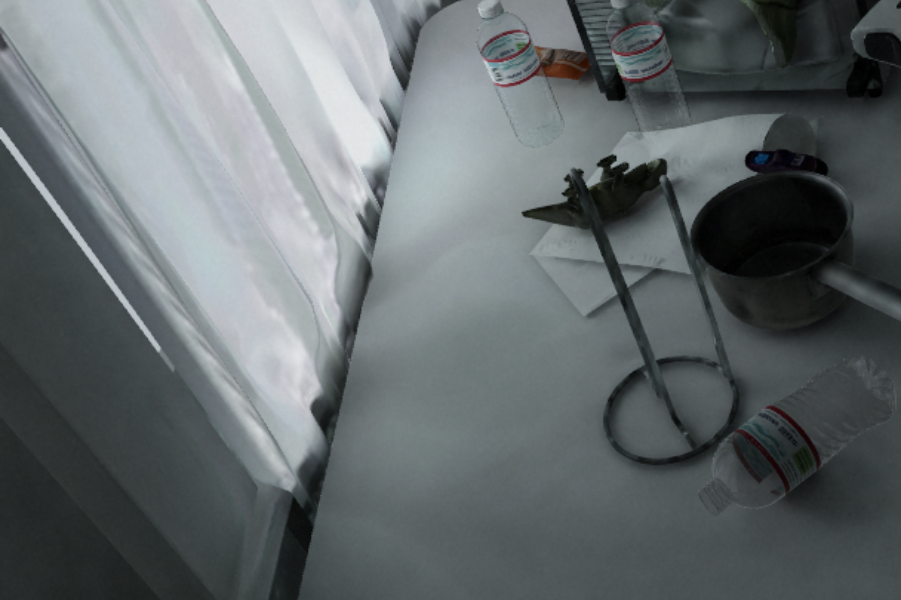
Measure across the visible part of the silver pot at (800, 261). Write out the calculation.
True size ≈ 14.4 cm
Edges: (816, 321), (819, 173)
Apparent size = √((819 - 816)² + (321 - 173)²) = 148 px
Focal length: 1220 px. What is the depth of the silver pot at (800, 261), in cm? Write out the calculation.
Depth = focal length · true size / apparent size = 1220 · 14.4 / 148 = 118.7 cm
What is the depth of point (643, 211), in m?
1.33
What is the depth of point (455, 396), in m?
1.21
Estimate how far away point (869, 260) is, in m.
1.18
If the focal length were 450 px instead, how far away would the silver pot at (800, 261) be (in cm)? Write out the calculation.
Depth = focal length · true size / apparent size = 450 · 14.4 / 148 = 43.8 cm
